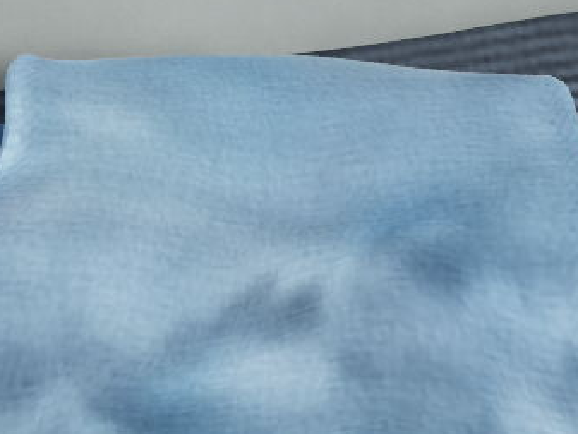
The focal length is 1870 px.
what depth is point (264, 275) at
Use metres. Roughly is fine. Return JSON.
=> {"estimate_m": 0.26}
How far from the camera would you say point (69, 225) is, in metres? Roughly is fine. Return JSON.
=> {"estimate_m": 0.26}
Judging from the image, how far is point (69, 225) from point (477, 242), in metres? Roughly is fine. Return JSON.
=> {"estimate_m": 0.06}
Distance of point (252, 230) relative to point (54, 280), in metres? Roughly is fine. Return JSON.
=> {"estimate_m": 0.03}
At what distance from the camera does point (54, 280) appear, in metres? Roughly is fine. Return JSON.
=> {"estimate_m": 0.25}
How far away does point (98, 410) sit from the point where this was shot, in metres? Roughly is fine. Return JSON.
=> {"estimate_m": 0.26}
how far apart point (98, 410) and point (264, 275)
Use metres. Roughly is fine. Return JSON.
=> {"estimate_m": 0.03}
